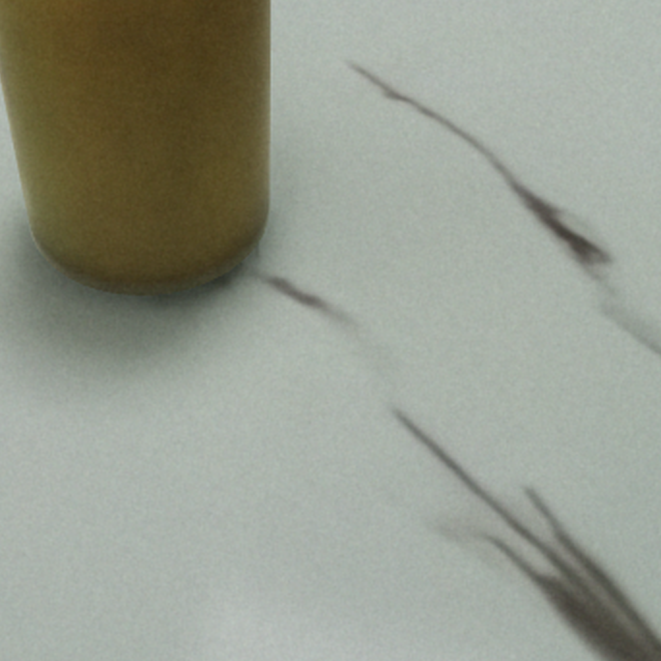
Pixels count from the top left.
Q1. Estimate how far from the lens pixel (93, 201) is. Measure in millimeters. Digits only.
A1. 201

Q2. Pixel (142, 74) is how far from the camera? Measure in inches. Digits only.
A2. 7.1

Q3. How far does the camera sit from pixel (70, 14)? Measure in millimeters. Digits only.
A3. 171

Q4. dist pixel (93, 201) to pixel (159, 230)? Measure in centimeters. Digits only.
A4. 1.3

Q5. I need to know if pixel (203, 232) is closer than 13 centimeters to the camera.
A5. no

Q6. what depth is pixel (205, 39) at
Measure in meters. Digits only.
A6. 0.180

